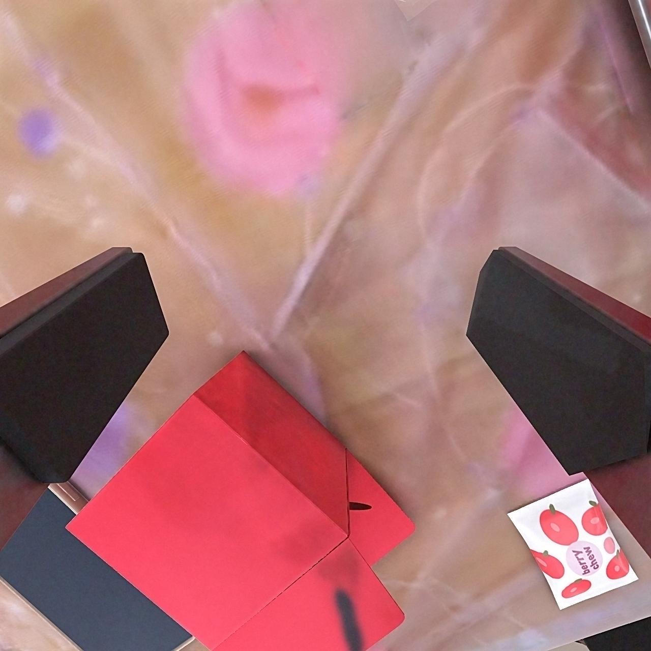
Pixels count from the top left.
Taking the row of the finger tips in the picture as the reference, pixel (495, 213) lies above it.
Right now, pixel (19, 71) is 18 cm from the gripper tips.
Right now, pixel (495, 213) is 11 cm from the gripper tips.
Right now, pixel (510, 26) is 15 cm from the gripper tips.
